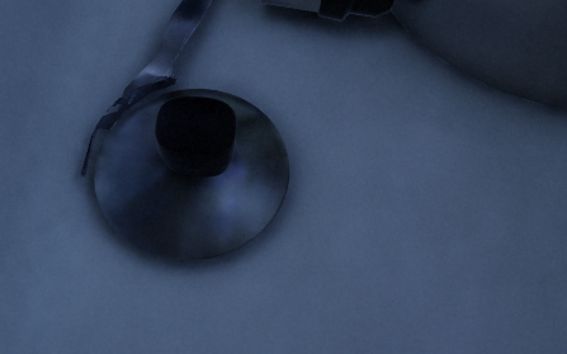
> how far away is point (0, 57) from the utensil located at (152, 79)
Give it in mm.
About 65 millimeters.
> camera distance: point (0, 57) less than point (88, 121)? (Y/N)
Y.
> What depth does the camera see the utensil located at (152, 79) at? Give it in mm.
About 215 millimeters.
> i need the depth for point (315, 310)
Give it in mm.
About 184 millimeters.
> Of point (513, 84) and point (230, 292), which sits deeper in the scene?
Point (513, 84).
> Distance of point (10, 201) from the lens? Give it in mm.
About 172 millimeters.
> Is point (456, 208) more than 110 millimeters from where the picture was taken? (Y/N)
Y.
